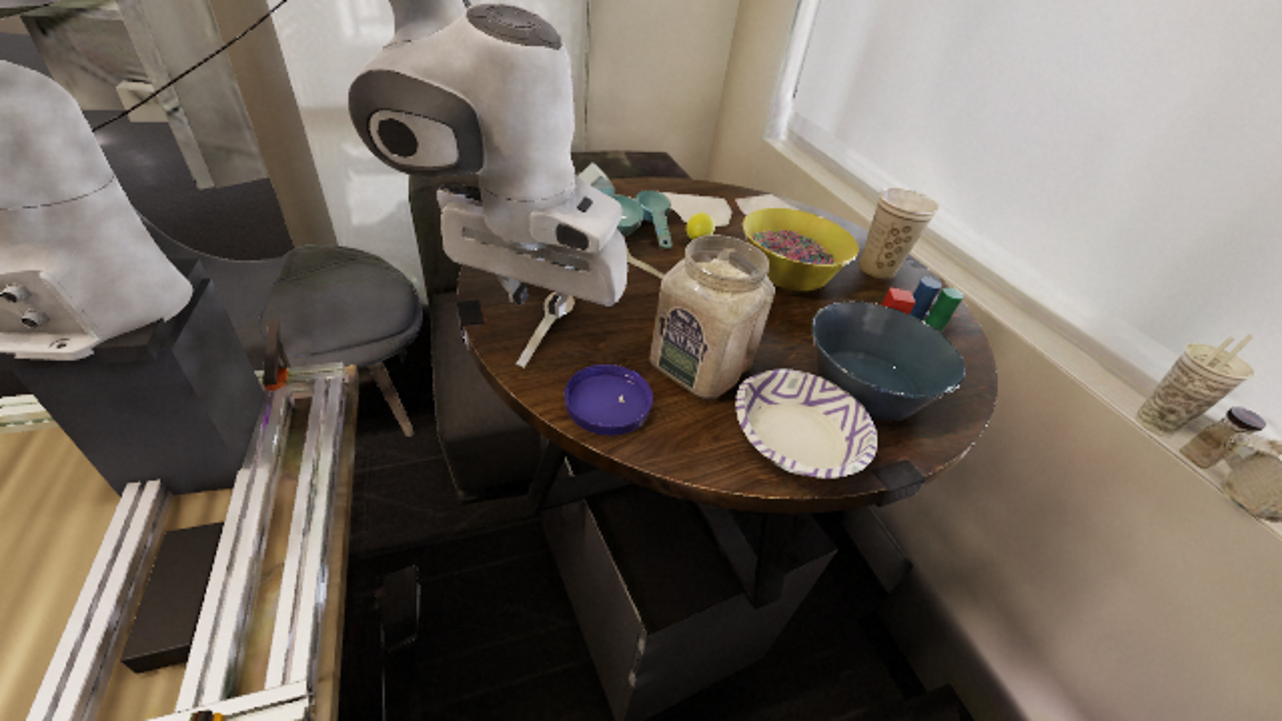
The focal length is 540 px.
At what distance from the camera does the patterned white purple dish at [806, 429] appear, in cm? Around 59.9 cm.
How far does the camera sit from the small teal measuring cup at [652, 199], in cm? It's roughly 95.6 cm from the lens.
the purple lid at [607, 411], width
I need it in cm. Close to 9.6 cm.
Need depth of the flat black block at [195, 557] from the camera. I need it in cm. Maybe 62.3 cm.
